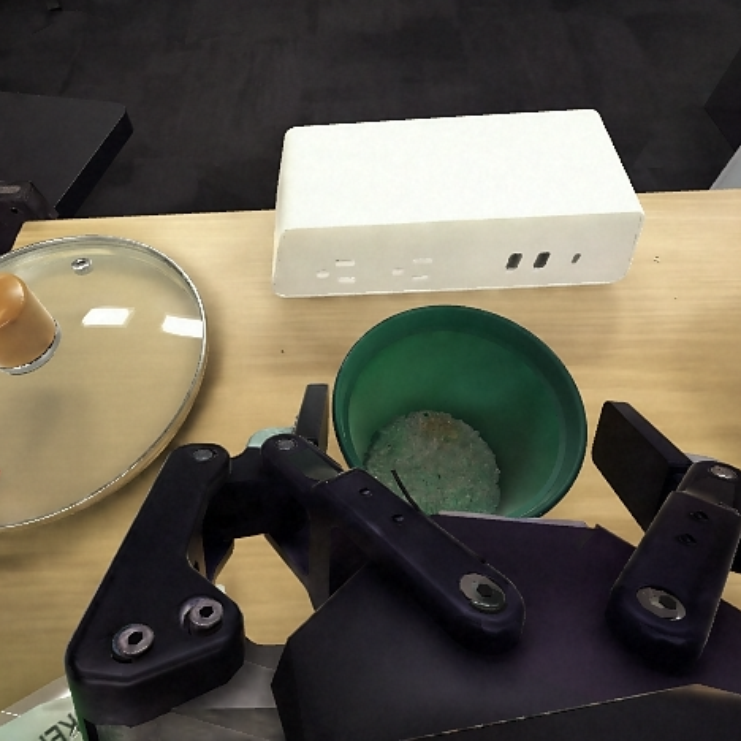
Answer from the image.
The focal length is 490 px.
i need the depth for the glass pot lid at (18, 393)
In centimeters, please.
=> approximately 22.3 cm
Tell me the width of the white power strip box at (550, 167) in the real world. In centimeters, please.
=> approximately 9.1 cm
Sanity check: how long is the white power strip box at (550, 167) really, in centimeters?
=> approximately 16.6 cm
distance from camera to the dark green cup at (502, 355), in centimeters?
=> approximately 16.9 cm
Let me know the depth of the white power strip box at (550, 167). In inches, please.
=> approximately 9.3 in
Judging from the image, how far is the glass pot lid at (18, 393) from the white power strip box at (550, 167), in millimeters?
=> approximately 272 mm
